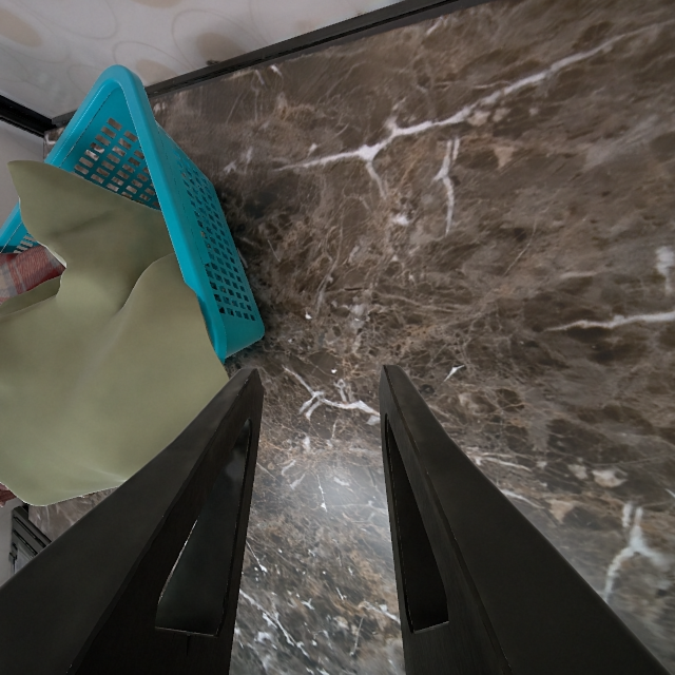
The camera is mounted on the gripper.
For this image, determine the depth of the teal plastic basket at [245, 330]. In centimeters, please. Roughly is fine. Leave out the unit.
26
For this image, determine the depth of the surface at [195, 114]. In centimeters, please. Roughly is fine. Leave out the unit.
35
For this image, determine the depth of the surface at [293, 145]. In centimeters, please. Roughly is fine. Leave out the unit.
29
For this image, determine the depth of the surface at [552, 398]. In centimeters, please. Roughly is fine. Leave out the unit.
20
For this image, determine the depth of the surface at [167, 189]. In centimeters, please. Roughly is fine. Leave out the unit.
21
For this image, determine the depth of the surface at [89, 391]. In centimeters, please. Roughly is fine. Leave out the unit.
18
